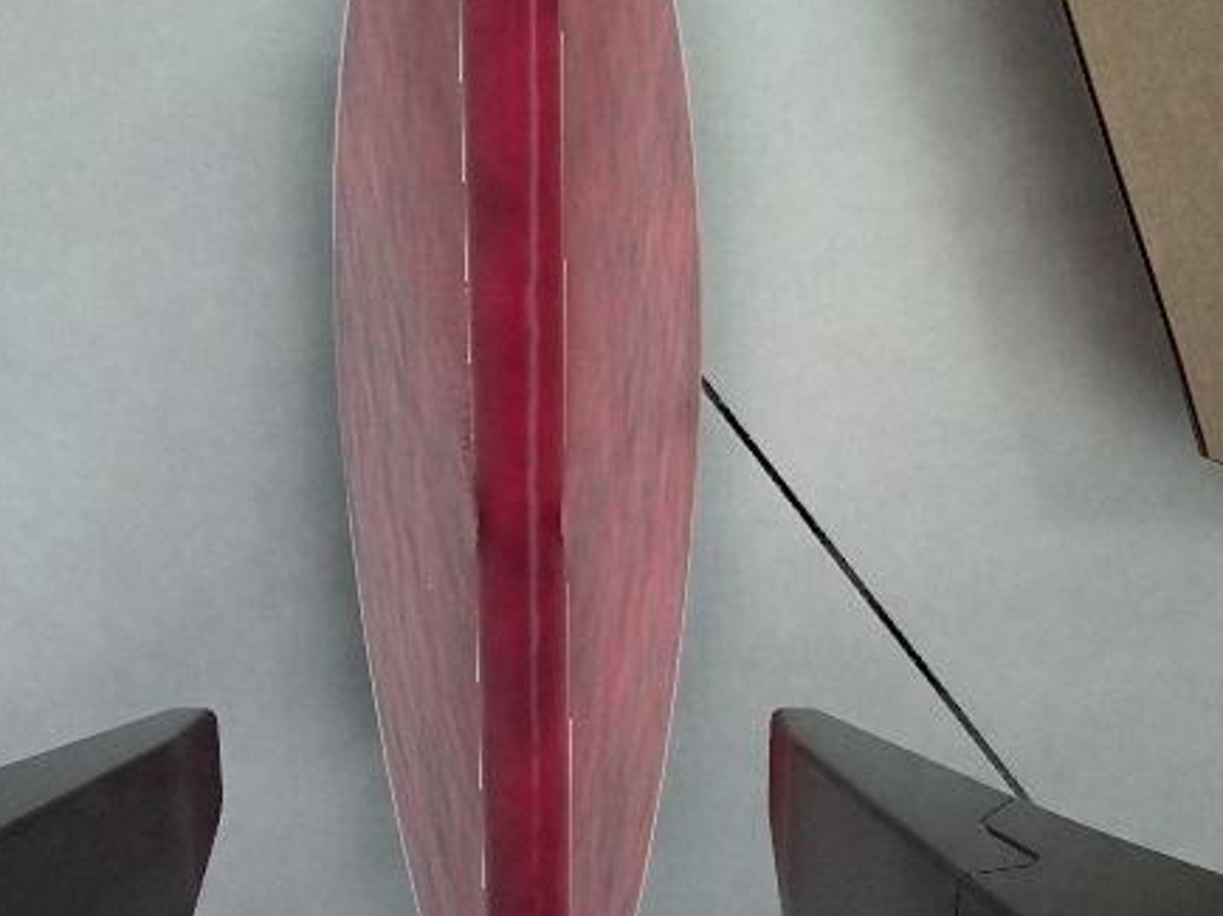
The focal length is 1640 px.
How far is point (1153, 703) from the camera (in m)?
0.216
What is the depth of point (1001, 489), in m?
0.212
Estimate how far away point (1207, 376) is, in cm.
18.4
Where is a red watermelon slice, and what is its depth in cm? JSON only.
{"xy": [474, 573], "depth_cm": 15.5}
